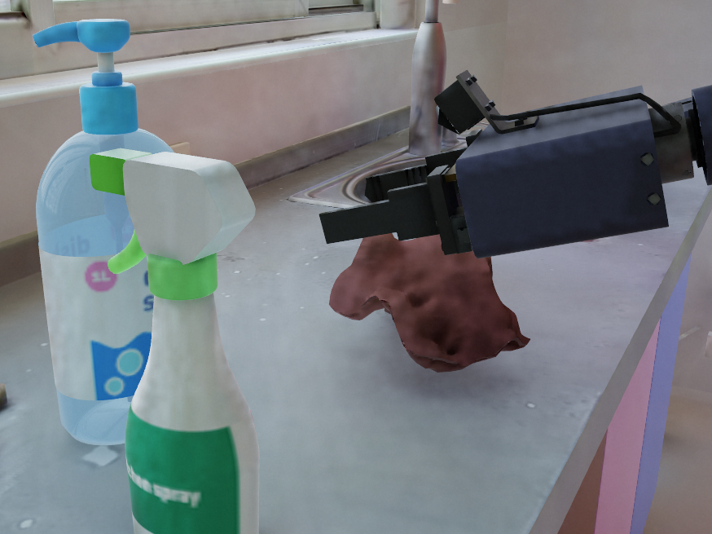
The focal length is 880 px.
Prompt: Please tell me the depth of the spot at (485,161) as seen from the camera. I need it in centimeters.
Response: 38.6

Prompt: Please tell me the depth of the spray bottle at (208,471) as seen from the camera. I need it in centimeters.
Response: 42.6

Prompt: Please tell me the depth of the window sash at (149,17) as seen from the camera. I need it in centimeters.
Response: 121.9

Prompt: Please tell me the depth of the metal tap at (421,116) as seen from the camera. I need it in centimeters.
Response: 149.3

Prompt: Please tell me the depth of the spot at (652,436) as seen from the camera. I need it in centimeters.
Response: 148.2

